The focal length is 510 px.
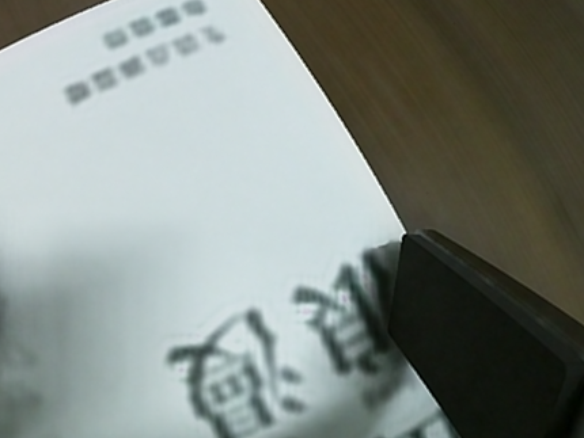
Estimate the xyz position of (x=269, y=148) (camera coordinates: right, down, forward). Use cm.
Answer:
(-0.4, -1.4, 9.9)

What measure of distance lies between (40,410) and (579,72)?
0.154 m

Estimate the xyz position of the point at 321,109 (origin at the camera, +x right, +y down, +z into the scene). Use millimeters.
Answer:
(6, -22, 104)

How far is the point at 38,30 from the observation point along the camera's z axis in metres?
0.100

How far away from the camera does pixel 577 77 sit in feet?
0.411

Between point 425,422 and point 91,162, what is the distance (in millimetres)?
81

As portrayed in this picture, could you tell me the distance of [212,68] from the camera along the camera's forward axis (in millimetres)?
102

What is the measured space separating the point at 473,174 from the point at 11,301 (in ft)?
0.319

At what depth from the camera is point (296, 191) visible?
0.098 meters

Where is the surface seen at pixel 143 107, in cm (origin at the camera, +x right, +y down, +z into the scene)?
(-2.9, -2.2, 9.7)

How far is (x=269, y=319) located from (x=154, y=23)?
0.066 metres

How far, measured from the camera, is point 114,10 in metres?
0.102

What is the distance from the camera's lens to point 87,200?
0.295 ft

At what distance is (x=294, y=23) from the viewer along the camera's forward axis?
0.111 m

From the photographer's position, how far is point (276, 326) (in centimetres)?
9.0

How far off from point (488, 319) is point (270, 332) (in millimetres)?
42

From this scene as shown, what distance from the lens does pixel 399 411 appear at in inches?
3.55
